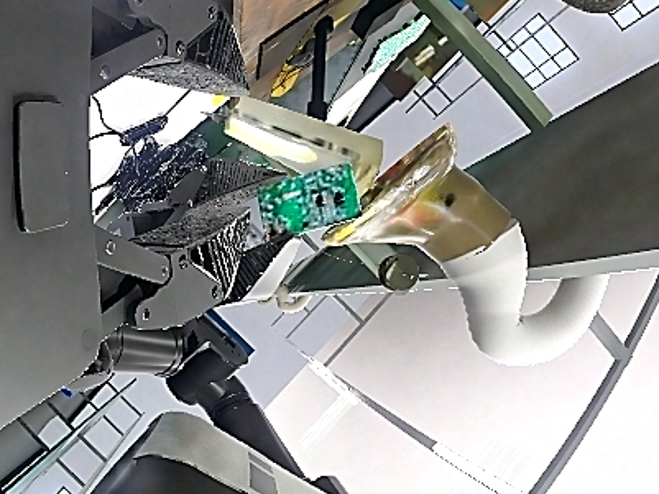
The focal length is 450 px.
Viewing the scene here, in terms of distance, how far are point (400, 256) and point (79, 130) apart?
587 millimetres

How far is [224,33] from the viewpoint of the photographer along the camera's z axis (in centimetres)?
14.9

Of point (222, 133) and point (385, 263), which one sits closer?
point (385, 263)

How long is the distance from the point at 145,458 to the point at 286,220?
0.182 metres

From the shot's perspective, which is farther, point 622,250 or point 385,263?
point 385,263

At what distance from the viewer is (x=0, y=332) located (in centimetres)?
5.9

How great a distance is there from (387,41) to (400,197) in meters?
0.973

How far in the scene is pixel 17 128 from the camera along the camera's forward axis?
0.190 ft

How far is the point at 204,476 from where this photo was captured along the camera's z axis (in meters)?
0.263

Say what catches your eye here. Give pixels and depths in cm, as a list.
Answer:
- flared hood (424, 187): 38.8 cm

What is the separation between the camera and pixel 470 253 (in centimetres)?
42.4

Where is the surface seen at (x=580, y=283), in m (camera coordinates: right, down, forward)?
(0.293, 0.047, 0.468)

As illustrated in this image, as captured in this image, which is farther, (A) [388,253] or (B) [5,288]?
(A) [388,253]

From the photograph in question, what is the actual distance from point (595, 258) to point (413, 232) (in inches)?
6.79

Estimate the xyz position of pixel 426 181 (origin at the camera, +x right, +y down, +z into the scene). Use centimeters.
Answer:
(8.4, -5.7, 37.9)

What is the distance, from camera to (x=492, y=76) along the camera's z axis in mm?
869

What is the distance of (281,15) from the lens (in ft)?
1.234

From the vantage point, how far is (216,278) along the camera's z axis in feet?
0.523
